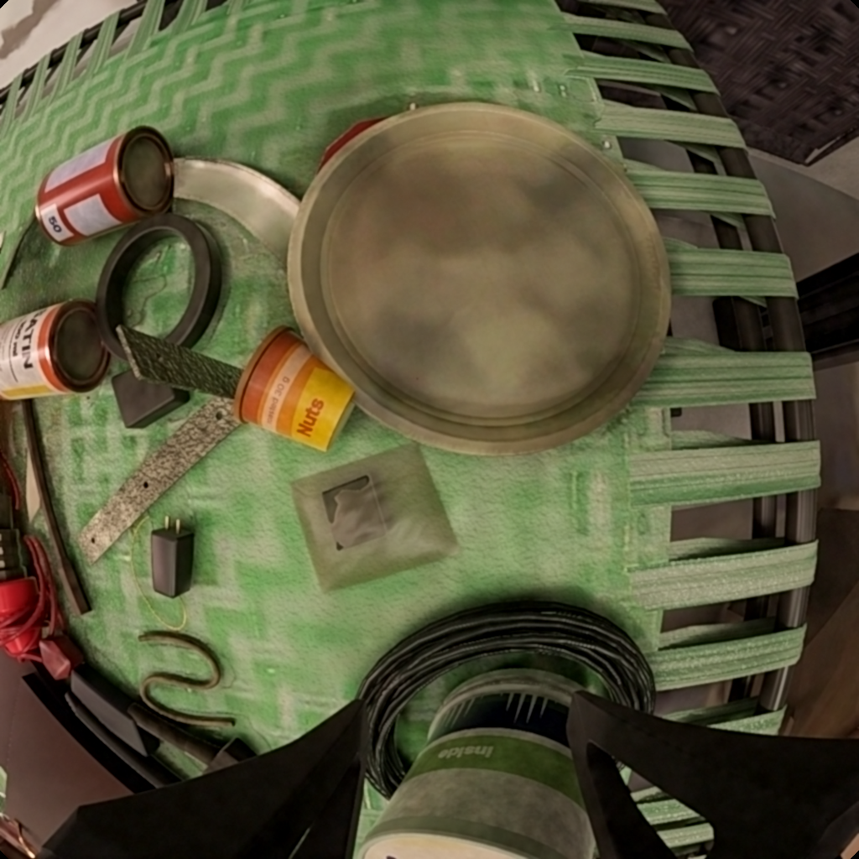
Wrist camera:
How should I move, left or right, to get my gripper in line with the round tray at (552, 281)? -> I'm going with right.
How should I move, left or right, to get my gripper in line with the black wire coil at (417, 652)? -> I'm going with left.
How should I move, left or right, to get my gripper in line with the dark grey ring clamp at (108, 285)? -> I'm going with left.
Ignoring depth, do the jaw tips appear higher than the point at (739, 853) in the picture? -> Yes.
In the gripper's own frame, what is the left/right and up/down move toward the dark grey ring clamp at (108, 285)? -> To line the gripper up with the dark grey ring clamp at (108, 285) in its own frame, it should move 9.7 inches to the left and 6.9 inches up.
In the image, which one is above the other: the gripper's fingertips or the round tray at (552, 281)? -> In the image, the round tray at (552, 281) is above the gripper's fingertips.
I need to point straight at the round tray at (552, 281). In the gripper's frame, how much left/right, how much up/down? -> Aligning the claw with the round tray at (552, 281) in the end effector's frame takes 2.4 inches to the right and 6.2 inches up.
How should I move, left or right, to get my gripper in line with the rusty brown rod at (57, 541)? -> I'm going with left.
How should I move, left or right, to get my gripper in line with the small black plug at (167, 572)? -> I'm going with left.
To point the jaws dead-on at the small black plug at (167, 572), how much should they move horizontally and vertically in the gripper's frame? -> Move the gripper 7.0 inches to the left and 0.8 inches down.
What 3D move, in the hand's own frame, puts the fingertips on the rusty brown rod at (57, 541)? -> In the gripper's own frame, the offset from the fingertips to the rusty brown rod at (57, 541) is 12.5 inches to the left, 0.8 inches down and 5.9 inches forward.
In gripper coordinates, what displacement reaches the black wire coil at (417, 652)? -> Using the gripper's own axes, the move from the fingertips to the black wire coil at (417, 652) is 0.7 inches to the left, 2.1 inches down and 4.8 inches forward.
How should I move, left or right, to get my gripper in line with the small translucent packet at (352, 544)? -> I'm going with left.
